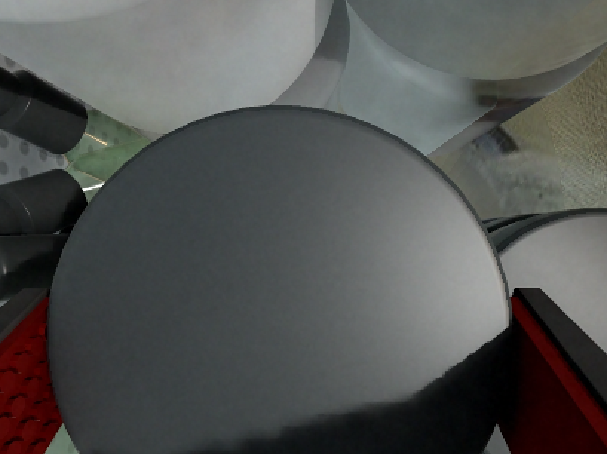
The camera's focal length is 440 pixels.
[request] Up or down in the image to point at the black stepped cylinder near <43, 106>?
[reply] up
[request] The black stepped cylinder near <43, 106> left of the gripper?
[reply] yes
[request] how far forward along the tool axis is the black stepped cylinder near <43, 106> relative to the finger tips
(Unit: centimetres) Digits only.
[reply] 6.9
